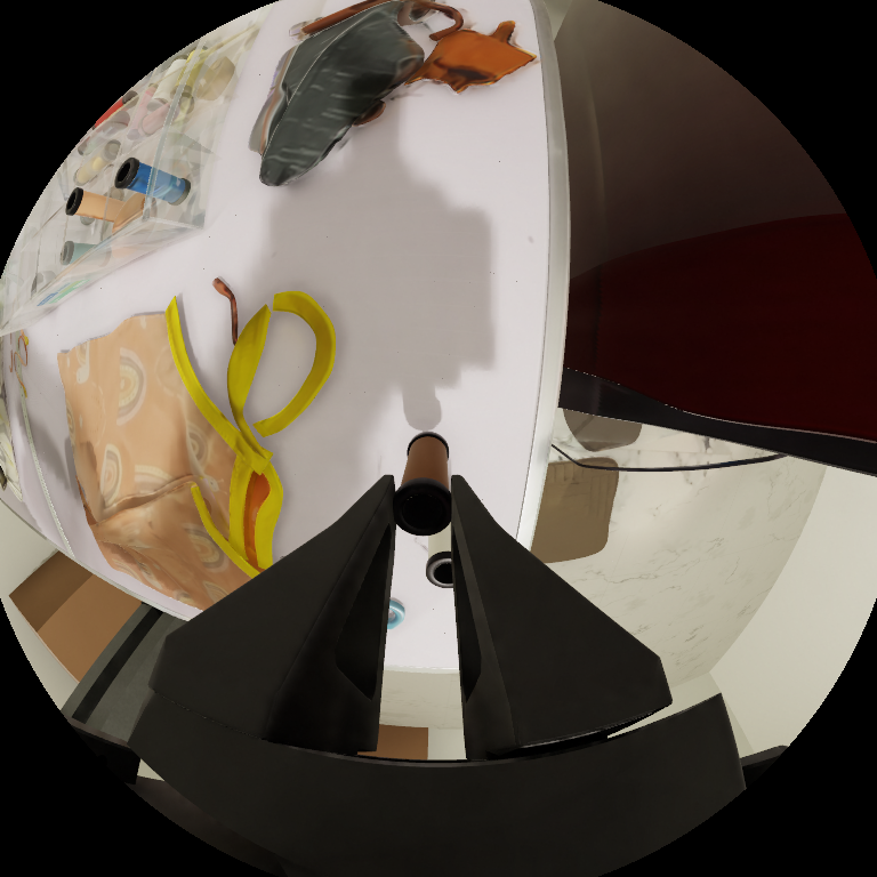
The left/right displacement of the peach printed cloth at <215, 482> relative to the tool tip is 0.138 m left.
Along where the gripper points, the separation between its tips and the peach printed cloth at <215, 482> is 0.054 m.
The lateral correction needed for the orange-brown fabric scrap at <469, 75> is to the right.
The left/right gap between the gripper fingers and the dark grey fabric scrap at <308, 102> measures 0.063 m left.
